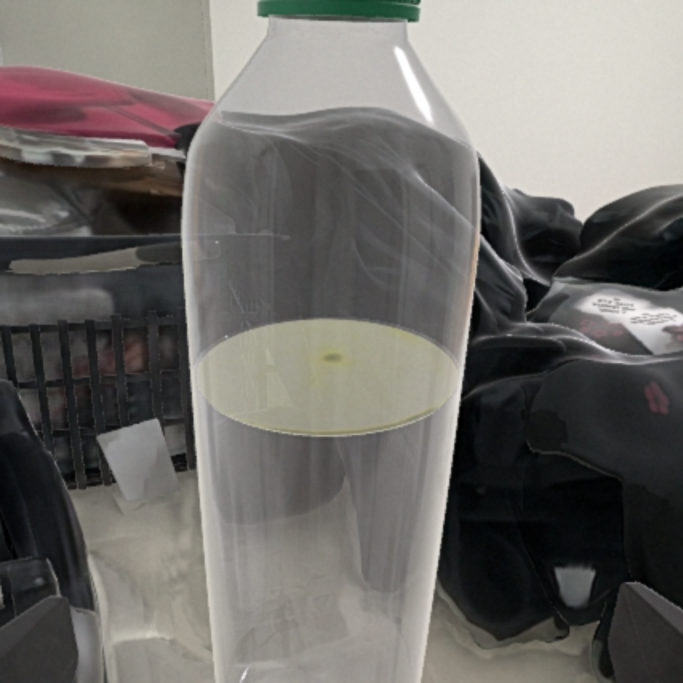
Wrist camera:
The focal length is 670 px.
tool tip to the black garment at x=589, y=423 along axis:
0.181 m.
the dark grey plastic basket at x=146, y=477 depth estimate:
0.365 m.
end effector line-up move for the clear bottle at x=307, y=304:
Left by 0.009 m, then up by 0.029 m.
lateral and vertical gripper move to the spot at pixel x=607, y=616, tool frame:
Right by 0.110 m, then down by 0.137 m.
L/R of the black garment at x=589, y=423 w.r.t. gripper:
Right.
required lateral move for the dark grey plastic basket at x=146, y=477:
Left.
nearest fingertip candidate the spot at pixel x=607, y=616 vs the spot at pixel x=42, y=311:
The spot at pixel x=607, y=616.
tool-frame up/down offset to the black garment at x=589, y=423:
Down by 0.068 m.
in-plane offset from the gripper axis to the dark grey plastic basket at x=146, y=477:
Left by 0.112 m, then down by 0.126 m.
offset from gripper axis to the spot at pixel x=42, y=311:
Left by 0.169 m, then down by 0.043 m.
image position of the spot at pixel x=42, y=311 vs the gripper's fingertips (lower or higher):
Higher.
